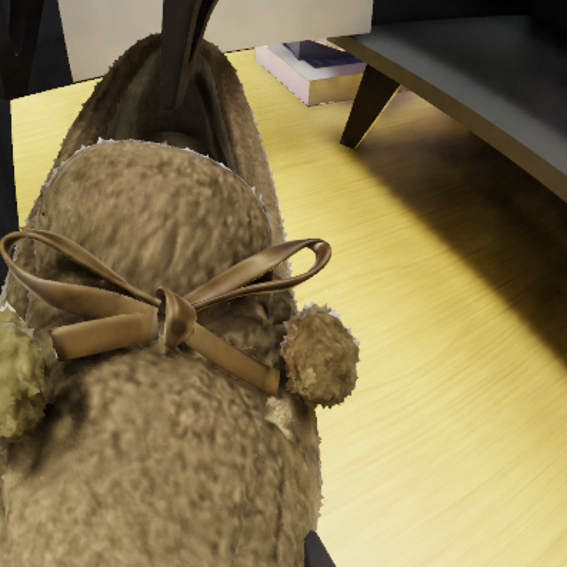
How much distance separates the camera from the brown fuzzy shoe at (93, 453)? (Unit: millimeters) roughly 80 millimeters
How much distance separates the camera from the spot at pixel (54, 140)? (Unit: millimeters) roughly 482 millimeters
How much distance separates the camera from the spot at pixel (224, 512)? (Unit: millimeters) roughly 88 millimeters
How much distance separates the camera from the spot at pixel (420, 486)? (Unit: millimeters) roughly 255 millimeters
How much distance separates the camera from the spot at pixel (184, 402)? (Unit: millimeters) roughly 93 millimeters
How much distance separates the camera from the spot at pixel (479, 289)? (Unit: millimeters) roughly 359 millimeters
